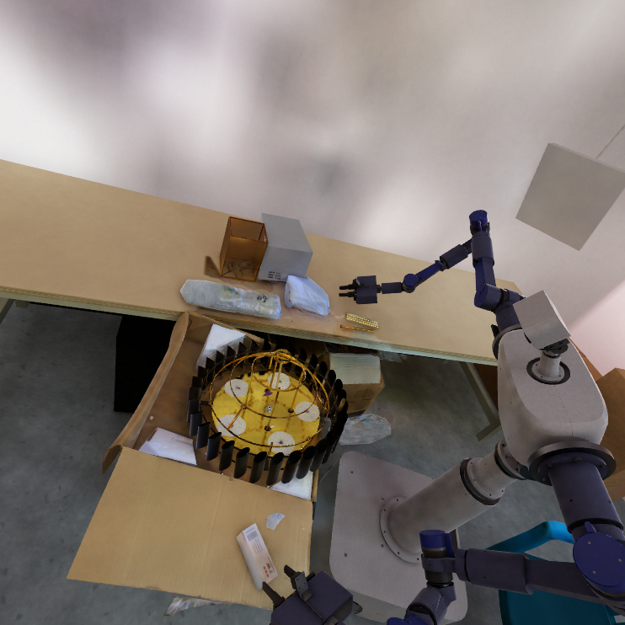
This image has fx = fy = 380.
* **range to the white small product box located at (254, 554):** 0.9 m.
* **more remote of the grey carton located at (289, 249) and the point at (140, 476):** The grey carton located at (289, 249).
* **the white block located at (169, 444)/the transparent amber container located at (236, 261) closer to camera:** The white block.
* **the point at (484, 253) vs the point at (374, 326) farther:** The point at (374, 326).
